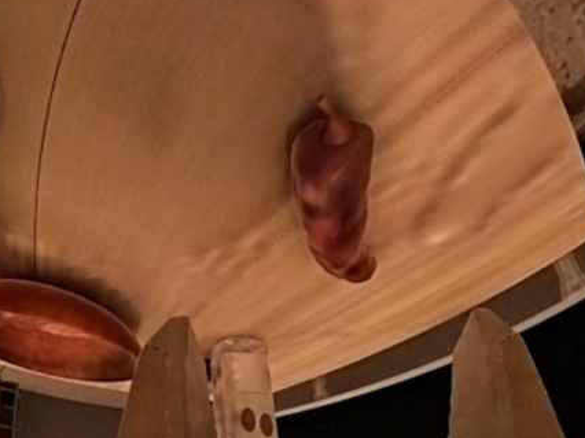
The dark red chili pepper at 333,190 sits 14.0 cm from the camera.
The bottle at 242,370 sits 33.6 cm from the camera.
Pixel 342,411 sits 114.1 cm from the camera.
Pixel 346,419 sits 111.0 cm from the camera.
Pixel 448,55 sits 12.9 cm from the camera.
